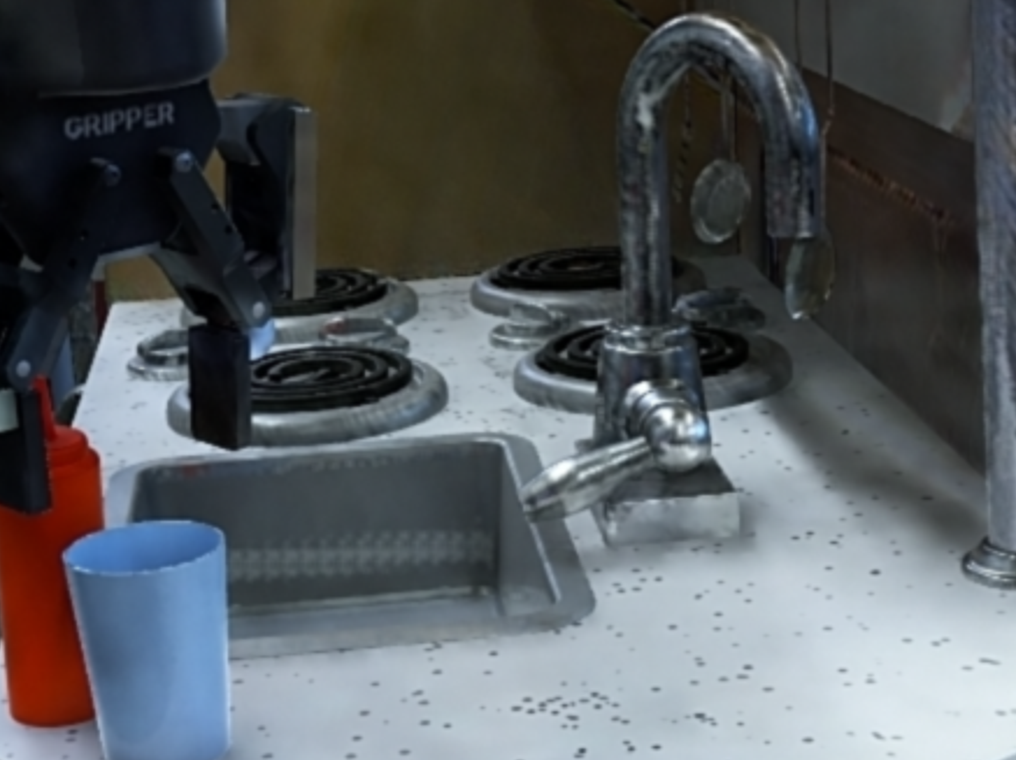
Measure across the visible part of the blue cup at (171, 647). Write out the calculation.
Physical span ≈ 4.2 cm
Edges: (84, 650), (227, 646)
Apparent span = √((227 − 84)² + (650 − 646)²) = 143 px
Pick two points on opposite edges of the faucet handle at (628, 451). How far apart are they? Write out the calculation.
Physical span ≈ 7.5 cm
Edges: (521, 505), (701, 415)
Apparent span = √((701 − 521)² + (505 − 415)²) = 201 px
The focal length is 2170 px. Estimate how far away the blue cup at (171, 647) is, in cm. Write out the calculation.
Distance from the camera = focal length × physical span ÷ apparent span = 2170 × 4.2 ÷ 143 = 63.7 cm
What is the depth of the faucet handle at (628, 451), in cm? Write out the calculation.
Distance from the camera = focal length × physical span ÷ apparent span = 2170 × 7.5 ÷ 201 = 81.0 cm
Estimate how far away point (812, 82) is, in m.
1.115
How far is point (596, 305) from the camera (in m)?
1.184
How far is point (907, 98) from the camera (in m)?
0.852
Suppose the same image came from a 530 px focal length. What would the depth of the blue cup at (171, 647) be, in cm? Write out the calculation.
Distance from the camera = focal length × physical span ÷ apparent span = 530 × 4.2 ÷ 143 = 15.6 cm
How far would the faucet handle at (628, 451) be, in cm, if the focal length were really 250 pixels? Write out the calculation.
Distance from the camera = focal length × physical span ÷ apparent span = 250 × 7.5 ÷ 201 = 9.3 cm
